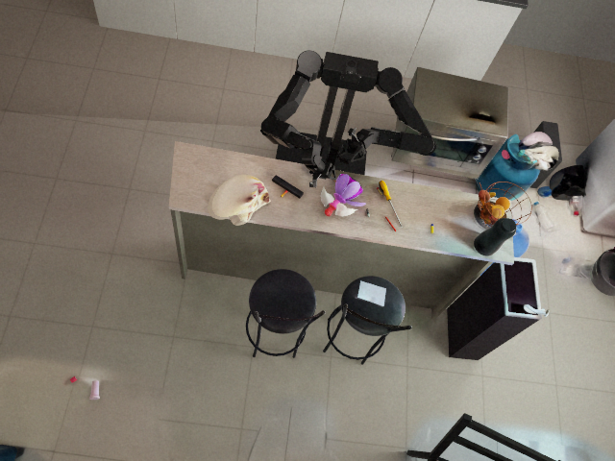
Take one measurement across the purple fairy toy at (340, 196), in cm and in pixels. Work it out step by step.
Real size ≈ 17.7 cm
Endpoints: (329, 204), (360, 184)
Size in the image = sqrt((360 - 329)^2 + (204 - 184)^2) = 37 px
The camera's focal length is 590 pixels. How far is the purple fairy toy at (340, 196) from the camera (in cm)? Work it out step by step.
Distance from the camera = focal length * real size / size in the image = 590 * 17.7 / 37 = 282.2 cm
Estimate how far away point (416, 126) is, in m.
2.926
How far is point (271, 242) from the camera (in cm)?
328.6
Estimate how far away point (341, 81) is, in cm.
289.4
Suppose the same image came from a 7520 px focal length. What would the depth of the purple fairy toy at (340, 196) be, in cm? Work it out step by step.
Distance from the camera = focal length * real size / size in the image = 7520 * 17.7 / 37 = 3597.4 cm
